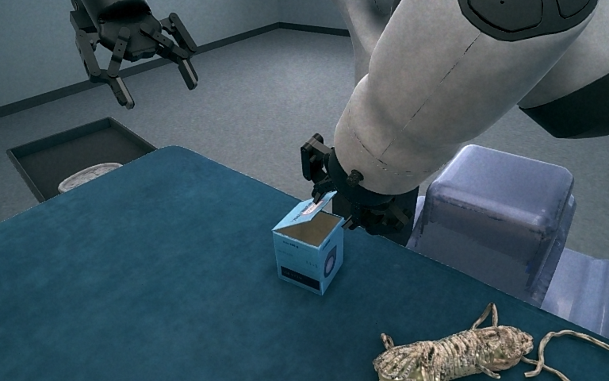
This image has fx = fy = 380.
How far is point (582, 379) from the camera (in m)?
0.398
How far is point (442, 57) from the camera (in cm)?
17.7
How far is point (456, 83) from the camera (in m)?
0.182
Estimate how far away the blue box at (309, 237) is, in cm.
50.5
